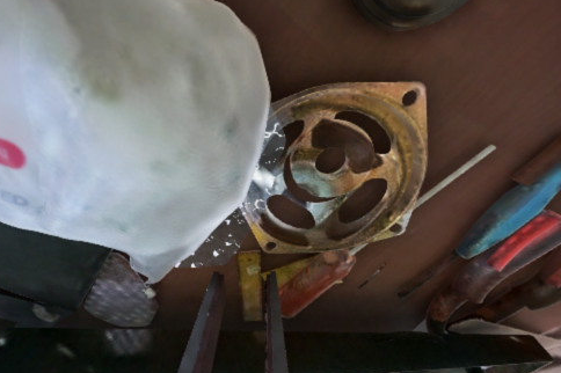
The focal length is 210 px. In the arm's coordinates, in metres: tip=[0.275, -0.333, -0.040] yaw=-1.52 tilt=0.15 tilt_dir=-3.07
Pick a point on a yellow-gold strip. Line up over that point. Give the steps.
Yellow-gold strip: at (253, 285)
Going straight down, the gripper lands at: (246, 273)
Offset right in the picture ≈ 0.004 m
Offset up in the picture ≈ -0.012 m
Picture right, in the arm's axes = (cos(yaw), sin(yaw)) = (cos(-1.52), sin(-1.52)) = (0.051, -0.999)
Picture up, in the arm's axes = (-sin(yaw), cos(yaw)) = (0.999, 0.051)
Move = offset right × picture right + offset up × picture up = 0.004 × (0.051, -0.999) + (-0.012) × (0.999, 0.051) = (-0.012, -0.005) m
Goal = tip + move = (0.275, -0.333) + (-0.012, -0.005) = (0.263, -0.338) m
Distance to move = √((-0.012)² + (-0.005)²) = 0.013 m
Already lined up (within 0.02 m)? 0.013 < 0.02, so yes
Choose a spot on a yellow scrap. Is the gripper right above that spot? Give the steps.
Yellow scrap: at (289, 271)
Going straight down, the gripper lands at: (246, 273)
Offset right in the picture ≈ 0.028 m
Offset up in the picture ≈ 0.001 m
Picture right, in the arm's axes = (cos(yaw), sin(yaw)) = (cos(-1.52), sin(-1.52)) = (0.051, -0.999)
Picture up, in the arm's axes = (-sin(yaw), cos(yaw)) = (0.999, 0.051)
Move = offset right × picture right + offset up × picture up = 0.028 × (0.051, -0.999) + 0.001 × (0.999, 0.051) = (0.002, -0.028) m
Goal = tip + move = (0.275, -0.333) + (0.002, -0.028) = (0.277, -0.361) m
Distance to move = √(0.002² + (-0.028)²) = 0.028 m
Lined up (within 0.02 m)? 0.028 ≥ 0.02, so no
